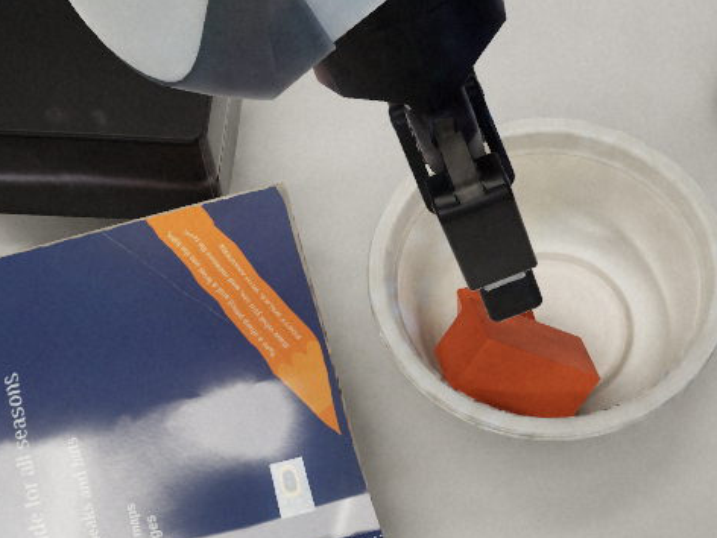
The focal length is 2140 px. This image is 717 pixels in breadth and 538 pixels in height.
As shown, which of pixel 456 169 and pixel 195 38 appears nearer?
pixel 195 38

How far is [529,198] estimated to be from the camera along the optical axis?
0.98m

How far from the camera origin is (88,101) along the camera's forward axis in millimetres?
955

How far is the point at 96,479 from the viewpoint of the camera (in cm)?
89.1

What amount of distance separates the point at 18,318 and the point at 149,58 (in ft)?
1.25

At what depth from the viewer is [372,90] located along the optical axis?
744 mm

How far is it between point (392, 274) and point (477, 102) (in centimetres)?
16.7

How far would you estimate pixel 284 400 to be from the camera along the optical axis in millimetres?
905

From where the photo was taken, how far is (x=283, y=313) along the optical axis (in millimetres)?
924

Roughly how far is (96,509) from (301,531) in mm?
86

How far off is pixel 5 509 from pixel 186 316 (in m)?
0.11

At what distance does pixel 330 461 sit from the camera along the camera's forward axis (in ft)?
2.92

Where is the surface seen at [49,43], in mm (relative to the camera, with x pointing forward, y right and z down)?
(972, -141, -103)

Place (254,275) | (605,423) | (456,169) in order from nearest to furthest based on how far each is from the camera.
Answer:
(456,169) < (605,423) < (254,275)

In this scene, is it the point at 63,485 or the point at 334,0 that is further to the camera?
the point at 63,485

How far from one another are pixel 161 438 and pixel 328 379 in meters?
0.07

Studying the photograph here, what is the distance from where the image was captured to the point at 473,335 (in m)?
0.90

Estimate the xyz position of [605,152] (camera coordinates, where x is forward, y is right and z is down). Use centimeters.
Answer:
(94.7, 10.9, -5.1)

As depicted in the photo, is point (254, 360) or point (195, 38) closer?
point (195, 38)

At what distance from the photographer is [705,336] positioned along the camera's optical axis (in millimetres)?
893

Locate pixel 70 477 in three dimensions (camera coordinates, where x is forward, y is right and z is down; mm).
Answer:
(892, -120, 87)

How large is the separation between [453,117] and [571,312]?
23.0cm

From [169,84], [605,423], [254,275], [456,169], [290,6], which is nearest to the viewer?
[290,6]
